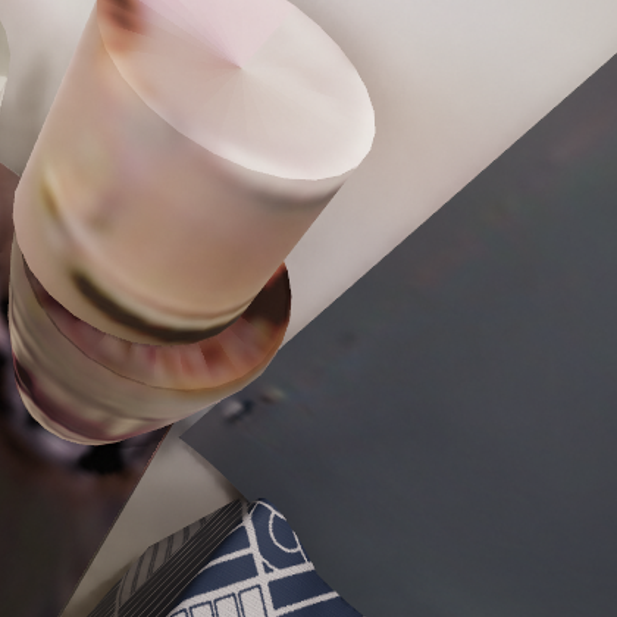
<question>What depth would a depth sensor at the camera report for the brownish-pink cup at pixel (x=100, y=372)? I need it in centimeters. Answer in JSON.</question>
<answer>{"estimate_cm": 12.0}</answer>
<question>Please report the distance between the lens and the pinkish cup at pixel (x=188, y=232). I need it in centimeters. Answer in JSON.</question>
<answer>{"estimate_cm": 10.2}</answer>
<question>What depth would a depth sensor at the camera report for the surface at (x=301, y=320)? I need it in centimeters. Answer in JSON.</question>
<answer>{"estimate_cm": 20.7}</answer>
